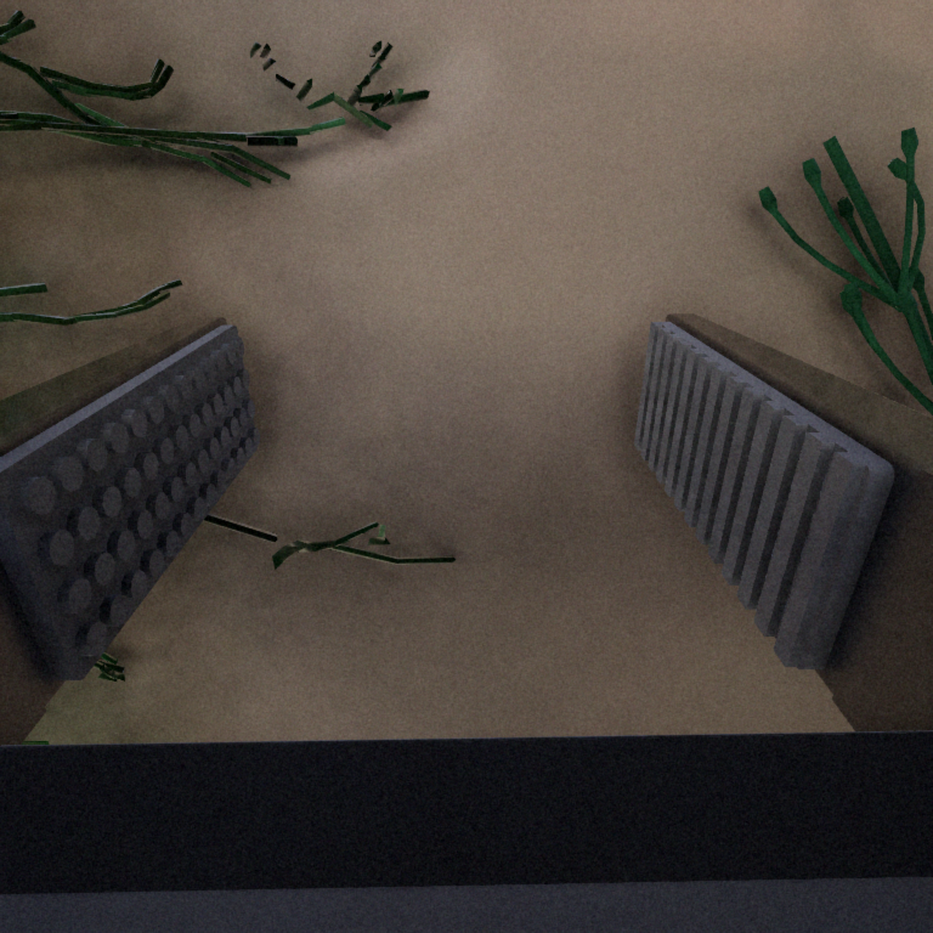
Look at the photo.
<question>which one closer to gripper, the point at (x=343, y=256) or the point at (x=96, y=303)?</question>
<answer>The point at (x=343, y=256)</answer>
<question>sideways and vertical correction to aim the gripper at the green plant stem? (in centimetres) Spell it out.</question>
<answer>Right nine centimetres and up one centimetre</answer>
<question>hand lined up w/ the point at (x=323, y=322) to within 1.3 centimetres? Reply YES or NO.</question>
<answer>NO</answer>
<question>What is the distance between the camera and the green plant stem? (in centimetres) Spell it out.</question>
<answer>Eleven centimetres</answer>
